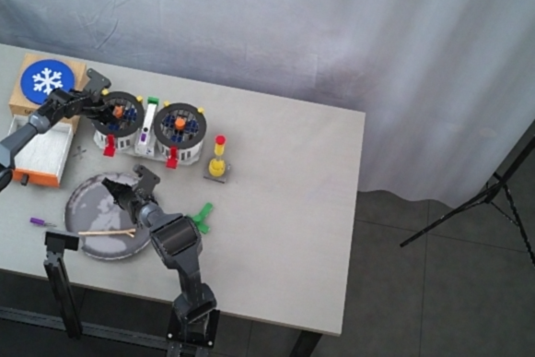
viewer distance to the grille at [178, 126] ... 2.31 m
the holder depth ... 2.36 m
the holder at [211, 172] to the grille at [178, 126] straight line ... 0.17 m
